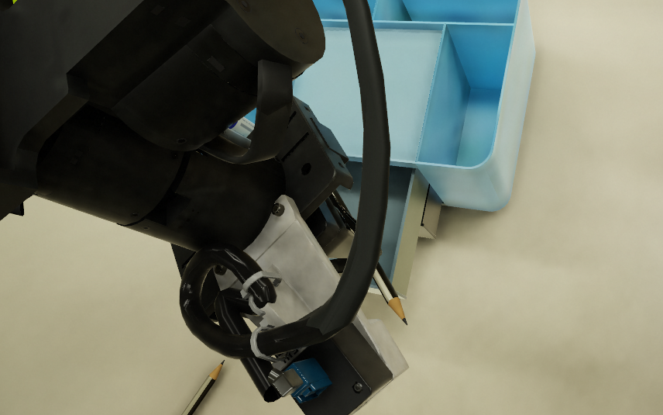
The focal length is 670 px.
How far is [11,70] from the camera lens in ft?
0.71

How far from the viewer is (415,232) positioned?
1.459 feet

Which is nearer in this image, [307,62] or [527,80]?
[307,62]

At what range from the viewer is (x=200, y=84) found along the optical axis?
20.7 centimetres

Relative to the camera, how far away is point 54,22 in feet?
0.67

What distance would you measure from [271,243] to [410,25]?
223 mm

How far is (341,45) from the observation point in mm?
467

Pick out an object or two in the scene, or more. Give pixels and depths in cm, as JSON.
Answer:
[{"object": "striped pencil", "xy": [191, 406], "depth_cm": 52.8}]

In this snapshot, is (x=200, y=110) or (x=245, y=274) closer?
(x=200, y=110)

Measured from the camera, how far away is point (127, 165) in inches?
9.65

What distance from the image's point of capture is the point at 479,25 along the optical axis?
42.5 centimetres

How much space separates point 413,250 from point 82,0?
0.967 ft

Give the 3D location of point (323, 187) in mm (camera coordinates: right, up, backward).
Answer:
(-3, 9, -286)

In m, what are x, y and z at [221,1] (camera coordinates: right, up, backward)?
(-0.031, 0.058, -0.189)

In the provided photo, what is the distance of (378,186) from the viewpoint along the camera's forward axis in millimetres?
210

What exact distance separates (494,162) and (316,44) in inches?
8.57

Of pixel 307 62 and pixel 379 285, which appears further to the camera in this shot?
pixel 379 285

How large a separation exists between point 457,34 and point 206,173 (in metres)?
0.24
